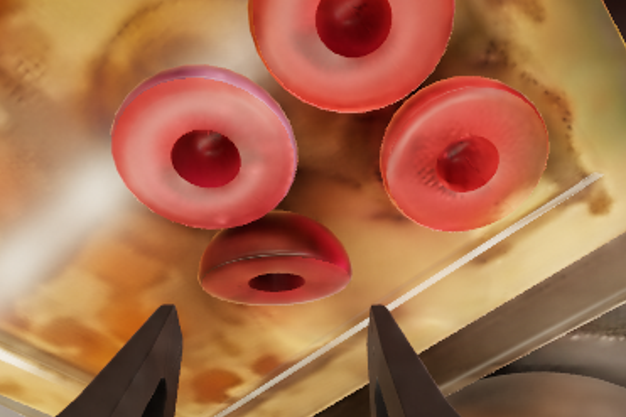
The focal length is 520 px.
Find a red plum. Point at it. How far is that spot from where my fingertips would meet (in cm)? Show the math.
Where the fingertips would meet: at (274, 321), depth ≈ 11.9 cm
Red plum: at (223, 130), depth ≈ 9.7 cm
Ahead = object depth − fingertip depth = 9.7 − 11.9 = -2.2 cm
Right of the fingertips ≈ -0.8 cm
Down from the fingertips ≈ -4.1 cm
Total distance = √(ahead² + right² + down²) = √((-2.2)² + (-0.8)² + (-4.1)²) = 4.7 cm
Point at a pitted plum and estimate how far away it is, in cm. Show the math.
Pixel: (280, 242)
Edges: (201, 258), (349, 258)
Apparent size = 349 − 201 = 148 px
True size ≈ 3.2 cm
Distance from the camera = focal length × true size ÷ apparent size = 520 × 3.2 ÷ 148 = 11.2 cm
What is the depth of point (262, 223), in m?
0.111
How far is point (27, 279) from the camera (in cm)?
13.5
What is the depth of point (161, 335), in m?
0.103
